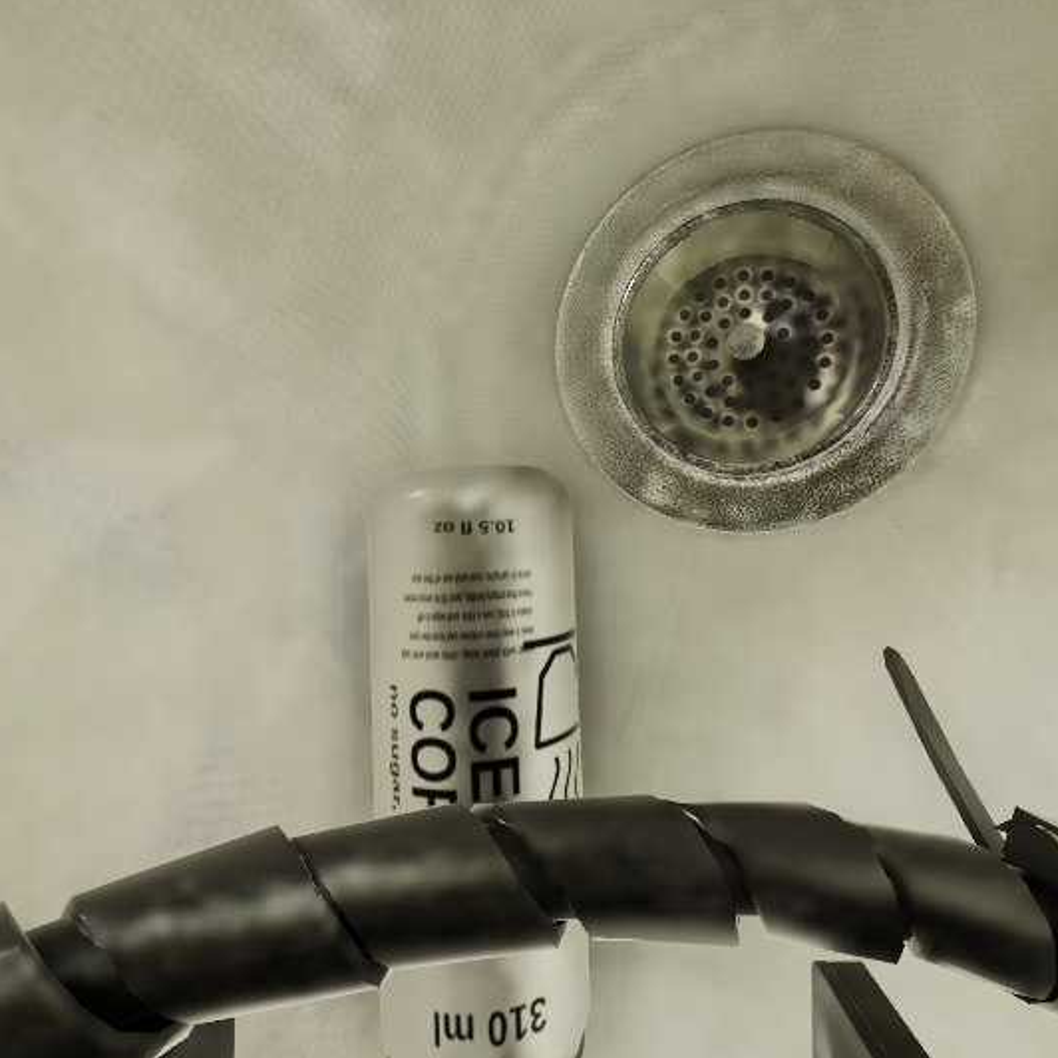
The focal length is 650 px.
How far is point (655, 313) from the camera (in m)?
0.212
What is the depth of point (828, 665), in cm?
18.1
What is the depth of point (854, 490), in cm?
17.9
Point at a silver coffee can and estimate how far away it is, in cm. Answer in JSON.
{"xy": [460, 734], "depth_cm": 15.5}
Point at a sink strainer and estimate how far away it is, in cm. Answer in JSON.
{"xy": [744, 362], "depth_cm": 20.9}
